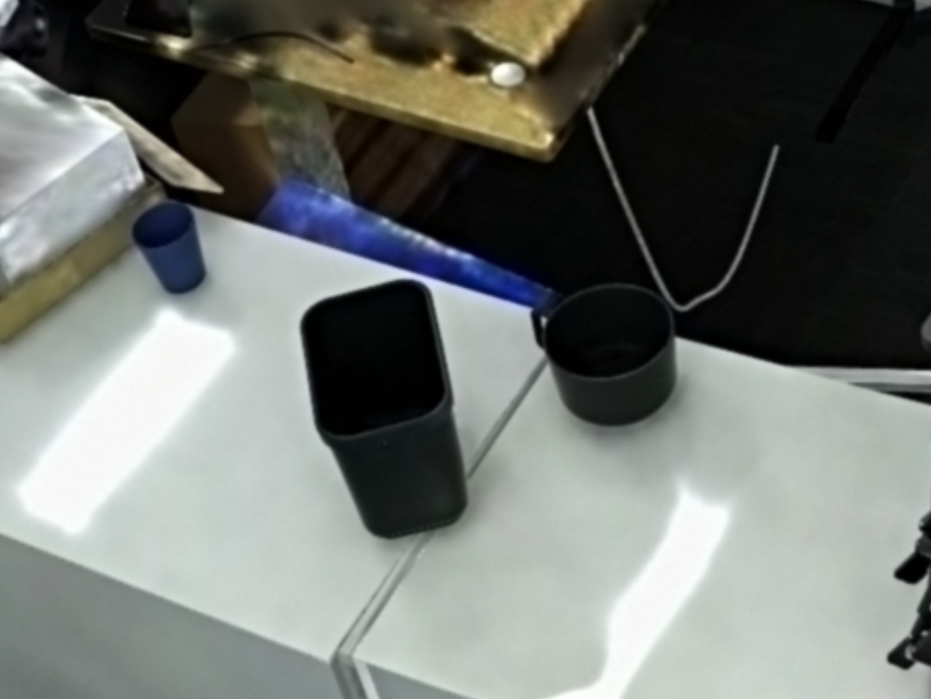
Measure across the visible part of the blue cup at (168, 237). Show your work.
Physical size ≈ 9.5 cm
Edge pixels: (151, 208), (198, 286)
Size in pixels = √((198 - 151)² + (286 - 208)²) = 91 px
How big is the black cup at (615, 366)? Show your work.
Physical size ≈ 14.3 cm
Edge pixels: (591, 288), (634, 424)
Size in pixels = √((634 - 591)² + (424 - 288)²) = 143 px
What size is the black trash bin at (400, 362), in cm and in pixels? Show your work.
Physical size ≈ 23.7 cm
Edge pixels: (359, 288), (409, 534)
Size in pixels = √((409 - 359)² + (534 - 288)²) = 251 px
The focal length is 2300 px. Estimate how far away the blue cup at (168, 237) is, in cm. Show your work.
Depth = focal length × physical size / size in pixels = 2300 × 9.5 / 91 = 240.1 cm
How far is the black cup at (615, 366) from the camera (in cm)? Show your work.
Depth = focal length × physical size / size in pixels = 2300 × 14.3 / 143 = 230.0 cm
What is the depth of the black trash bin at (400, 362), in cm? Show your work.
Depth = focal length × physical size / size in pixels = 2300 × 23.7 / 251 = 217.2 cm
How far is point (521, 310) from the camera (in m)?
2.356
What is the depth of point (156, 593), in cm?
218.0
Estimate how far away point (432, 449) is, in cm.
207.6
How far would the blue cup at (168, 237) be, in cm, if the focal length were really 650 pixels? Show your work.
Depth = focal length × physical size / size in pixels = 650 × 9.5 / 91 = 67.9 cm
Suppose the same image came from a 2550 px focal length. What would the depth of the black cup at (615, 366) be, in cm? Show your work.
Depth = focal length × physical size / size in pixels = 2550 × 14.3 / 143 = 255.0 cm
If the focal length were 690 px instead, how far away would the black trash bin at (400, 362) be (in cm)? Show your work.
Depth = focal length × physical size / size in pixels = 690 × 23.7 / 251 = 65.2 cm
